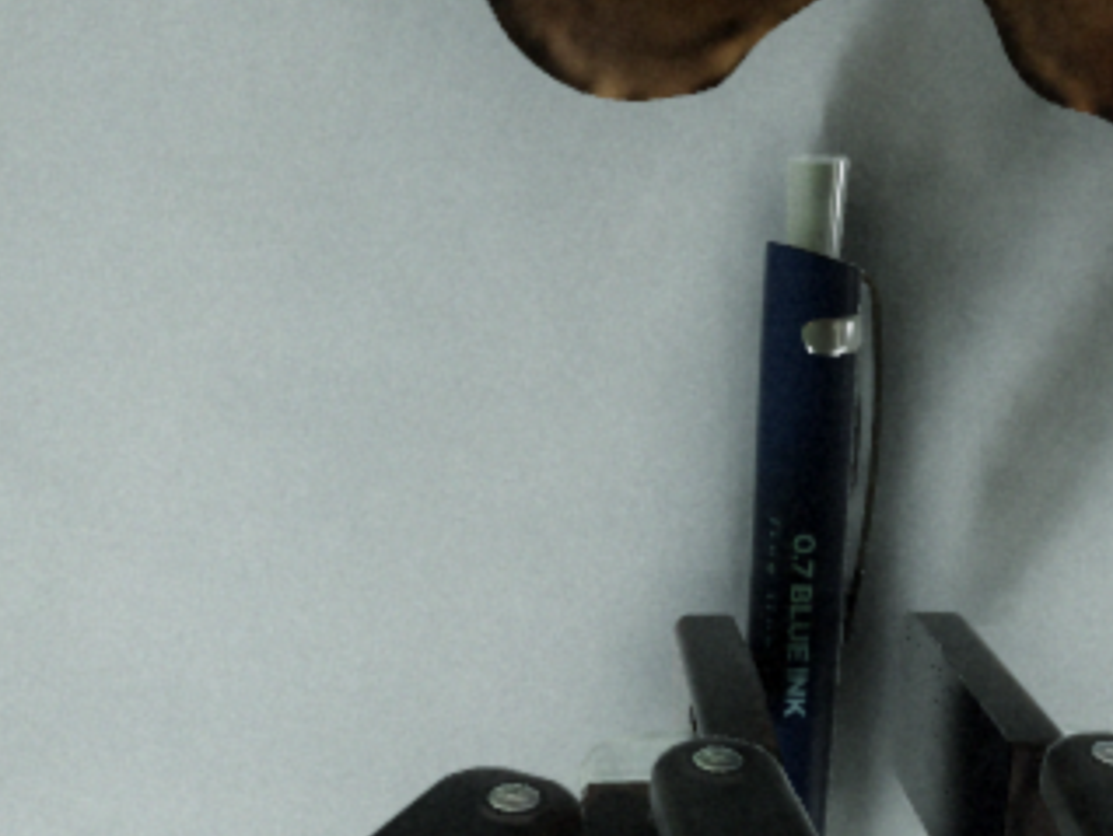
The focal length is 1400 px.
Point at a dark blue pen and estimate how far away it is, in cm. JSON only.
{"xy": [810, 327], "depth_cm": 15.4}
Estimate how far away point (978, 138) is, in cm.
16.0
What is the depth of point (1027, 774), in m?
0.13
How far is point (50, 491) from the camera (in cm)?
17.2
